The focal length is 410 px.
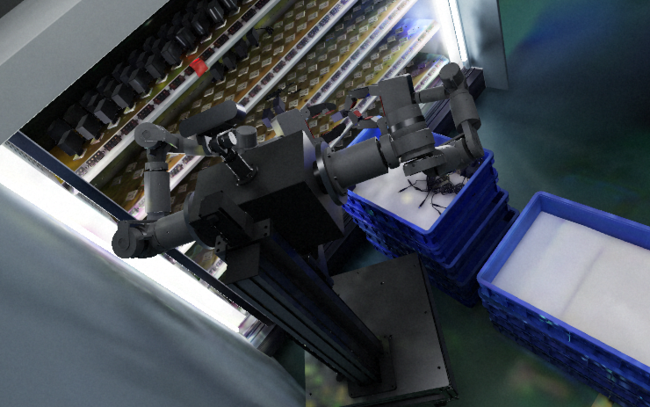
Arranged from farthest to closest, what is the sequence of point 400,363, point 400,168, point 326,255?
point 326,255 → point 400,168 → point 400,363

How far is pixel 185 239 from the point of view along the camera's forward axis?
1122 millimetres

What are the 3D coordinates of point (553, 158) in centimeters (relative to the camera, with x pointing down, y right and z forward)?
(-23.0, 117.3, 209.5)

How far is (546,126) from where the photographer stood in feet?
7.321

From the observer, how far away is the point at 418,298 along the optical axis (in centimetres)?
152.8

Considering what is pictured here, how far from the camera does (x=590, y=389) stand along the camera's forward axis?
1.476 metres

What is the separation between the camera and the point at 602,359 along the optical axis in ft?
3.994

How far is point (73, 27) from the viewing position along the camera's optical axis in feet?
3.434

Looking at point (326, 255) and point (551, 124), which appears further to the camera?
point (551, 124)

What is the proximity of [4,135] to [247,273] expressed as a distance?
2.431ft

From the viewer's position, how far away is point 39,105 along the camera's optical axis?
105.6 centimetres

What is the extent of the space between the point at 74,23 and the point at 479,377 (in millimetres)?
1818

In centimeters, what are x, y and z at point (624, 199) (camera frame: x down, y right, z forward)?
(-1.6, 133.8, 182.1)

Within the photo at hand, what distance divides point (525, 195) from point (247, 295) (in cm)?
165.9

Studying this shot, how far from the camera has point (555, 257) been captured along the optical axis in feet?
4.756

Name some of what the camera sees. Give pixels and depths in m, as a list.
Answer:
- black adapter (172, 57): 1.431 m
- empty blue bin (649, 237): 1.295 m

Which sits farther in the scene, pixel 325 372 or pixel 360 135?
pixel 360 135

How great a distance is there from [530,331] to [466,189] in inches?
21.64
